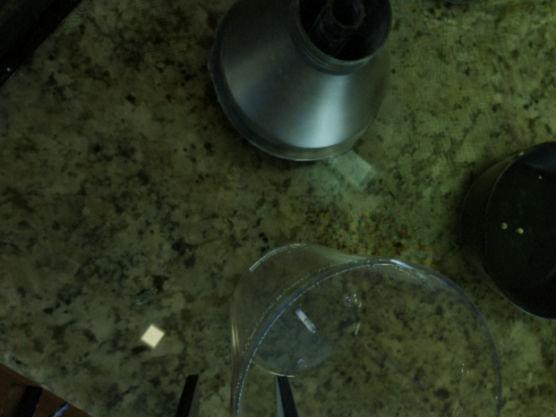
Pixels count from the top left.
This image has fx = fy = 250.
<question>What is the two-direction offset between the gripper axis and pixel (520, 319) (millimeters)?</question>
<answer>right by 288 mm, down by 18 mm</answer>
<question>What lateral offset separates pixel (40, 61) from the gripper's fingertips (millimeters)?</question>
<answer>left by 150 mm</answer>
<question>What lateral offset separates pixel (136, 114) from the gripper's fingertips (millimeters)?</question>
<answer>left by 82 mm</answer>
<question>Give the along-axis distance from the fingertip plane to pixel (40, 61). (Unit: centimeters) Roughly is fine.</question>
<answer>5 cm</answer>
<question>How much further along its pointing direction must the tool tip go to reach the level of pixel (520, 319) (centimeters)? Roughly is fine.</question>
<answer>12 cm</answer>
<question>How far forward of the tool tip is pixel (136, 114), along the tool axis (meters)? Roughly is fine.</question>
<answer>0.06 m</answer>
